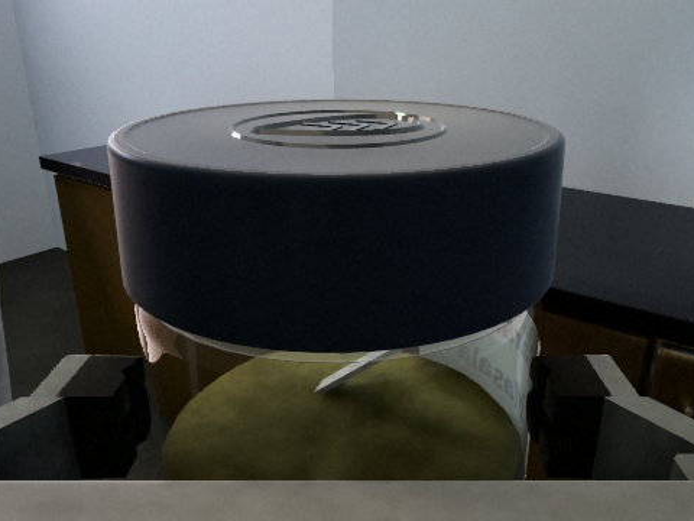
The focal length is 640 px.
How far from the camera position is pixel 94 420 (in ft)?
0.373

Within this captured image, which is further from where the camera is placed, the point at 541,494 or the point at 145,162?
the point at 145,162

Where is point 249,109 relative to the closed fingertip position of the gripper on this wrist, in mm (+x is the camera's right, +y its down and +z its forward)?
(-22, -61, 21)

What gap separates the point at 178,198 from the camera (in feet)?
0.309

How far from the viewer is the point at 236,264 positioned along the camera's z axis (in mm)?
93

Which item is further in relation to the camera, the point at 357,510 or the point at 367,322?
the point at 367,322

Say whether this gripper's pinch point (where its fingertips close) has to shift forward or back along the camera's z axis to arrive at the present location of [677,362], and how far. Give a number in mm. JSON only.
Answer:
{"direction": "forward", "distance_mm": 834}

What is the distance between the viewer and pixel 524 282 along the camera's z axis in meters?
0.105

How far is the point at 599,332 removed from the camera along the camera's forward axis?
1.033m

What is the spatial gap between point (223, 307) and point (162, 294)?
13 mm

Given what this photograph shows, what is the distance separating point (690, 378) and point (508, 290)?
3.307 feet

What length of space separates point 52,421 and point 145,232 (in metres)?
0.038

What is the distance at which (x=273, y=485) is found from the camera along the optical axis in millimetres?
78

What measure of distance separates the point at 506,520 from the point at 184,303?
5.7 cm

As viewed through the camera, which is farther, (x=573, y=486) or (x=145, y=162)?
(x=145, y=162)

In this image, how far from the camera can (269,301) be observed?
0.308ft

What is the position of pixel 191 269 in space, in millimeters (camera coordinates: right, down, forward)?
(-24, 1, 97)

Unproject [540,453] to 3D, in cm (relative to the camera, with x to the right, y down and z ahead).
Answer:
(3.7, 3.7, 12.1)

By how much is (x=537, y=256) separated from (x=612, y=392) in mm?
28

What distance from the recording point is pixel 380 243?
90 millimetres

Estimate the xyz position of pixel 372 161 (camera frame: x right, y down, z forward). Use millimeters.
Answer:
(4, -15, 98)

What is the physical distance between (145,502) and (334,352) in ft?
0.110

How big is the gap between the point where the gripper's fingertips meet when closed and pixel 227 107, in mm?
71

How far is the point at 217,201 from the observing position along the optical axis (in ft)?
0.299

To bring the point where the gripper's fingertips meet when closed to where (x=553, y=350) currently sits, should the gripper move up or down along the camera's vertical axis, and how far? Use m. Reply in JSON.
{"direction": "down", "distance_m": 0.132}
